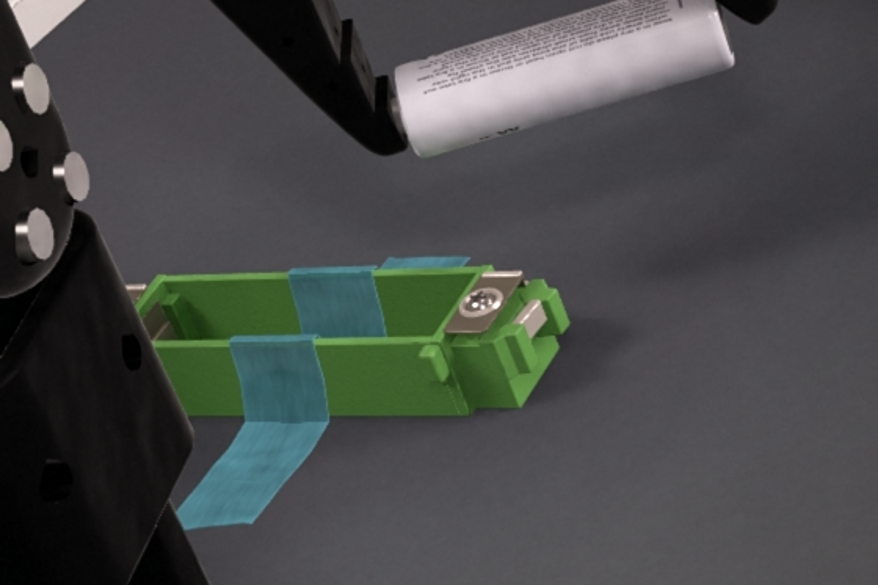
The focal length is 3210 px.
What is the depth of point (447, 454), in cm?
47.4
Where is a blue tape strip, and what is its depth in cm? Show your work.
Pixel: (242, 488)
Edge pixels: (236, 369), (326, 427)
Size in pixels = sqrt((326 - 236)**2 + (427 - 369)**2) = 107 px
True size ~ 1.7 cm
Distance = focal length * true size / size in pixels = 3210 * 1.7 / 107 = 51.0 cm
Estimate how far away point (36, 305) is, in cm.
30.9
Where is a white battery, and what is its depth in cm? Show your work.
Pixel: (502, 76)
Edge pixels: (393, 117), (724, 19)
Size in pixels = sqrt((724 - 393)**2 + (117 - 19)**2) = 345 px
True size ~ 5.0 cm
Distance = focal length * true size / size in pixels = 3210 * 5.0 / 345 = 46.5 cm
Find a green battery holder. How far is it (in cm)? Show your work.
Pixel: (430, 350)
Edge pixels: (313, 346), (554, 337)
Size in pixels = sqrt((554 - 313)**2 + (346 - 337)**2) = 241 px
True size ~ 3.6 cm
Distance = focal length * true size / size in pixels = 3210 * 3.6 / 241 = 48.0 cm
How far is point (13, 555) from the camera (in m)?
0.31
